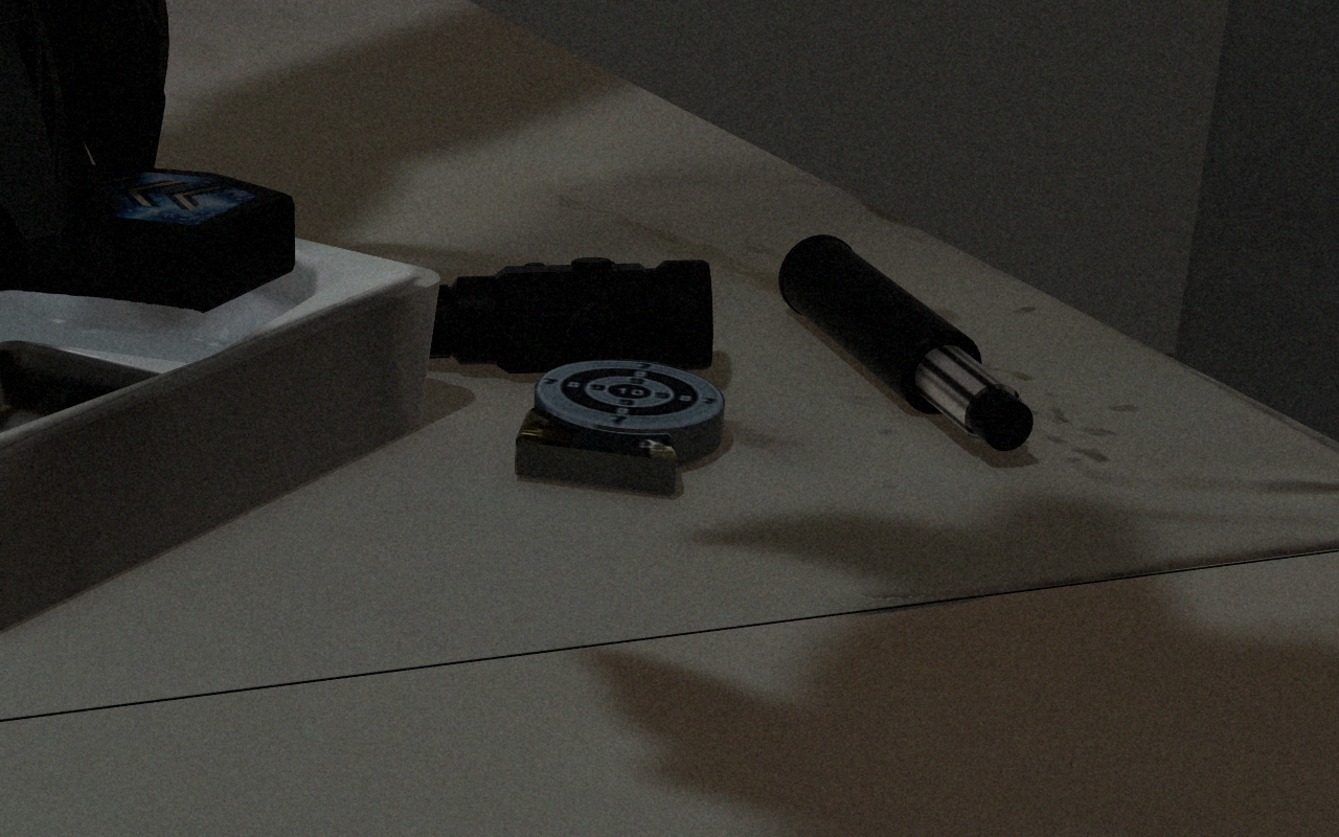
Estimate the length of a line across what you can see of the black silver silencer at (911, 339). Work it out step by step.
Physical span ≈ 2.2 cm
Opposite edges: (880, 379), (934, 311)
Span in the image = sqrt((934 - 880)^2 + (379 - 311)^2) = 87 px
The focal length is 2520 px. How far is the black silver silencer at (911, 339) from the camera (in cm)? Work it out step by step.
Depth = focal length * physical span / span in the image = 2520 * 2.2 / 87 = 63.7 cm
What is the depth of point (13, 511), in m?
0.462
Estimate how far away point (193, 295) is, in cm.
55.0
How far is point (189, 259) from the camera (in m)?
0.547
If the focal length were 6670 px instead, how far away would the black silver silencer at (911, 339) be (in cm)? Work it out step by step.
Depth = focal length * physical span / span in the image = 6670 * 2.2 / 87 = 168.7 cm
